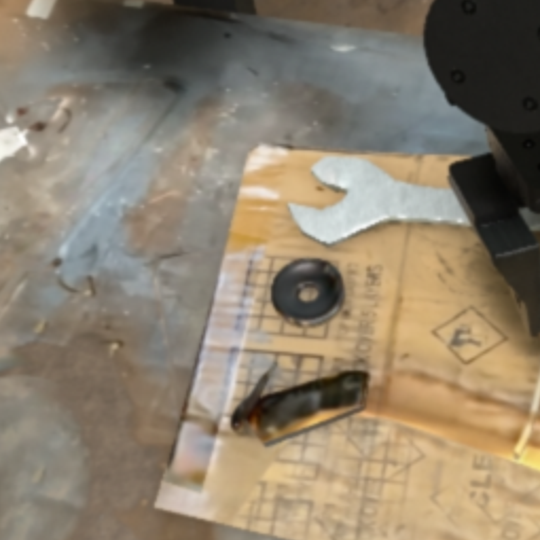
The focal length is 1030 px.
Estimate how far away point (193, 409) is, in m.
0.56
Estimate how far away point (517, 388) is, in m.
0.55
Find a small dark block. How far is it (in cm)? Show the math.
Pixel: (310, 407)
Edges: (241, 401), (361, 412)
Apparent size = sqrt((361 - 241)^2 + (412 - 401)^2) = 121 px
True size ≈ 6.5 cm
Depth = focal length * true size / apparent size = 1030 * 6.5 / 121 = 55.3 cm
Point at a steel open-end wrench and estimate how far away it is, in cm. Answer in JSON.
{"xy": [382, 200], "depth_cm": 61.3}
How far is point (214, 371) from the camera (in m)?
0.58
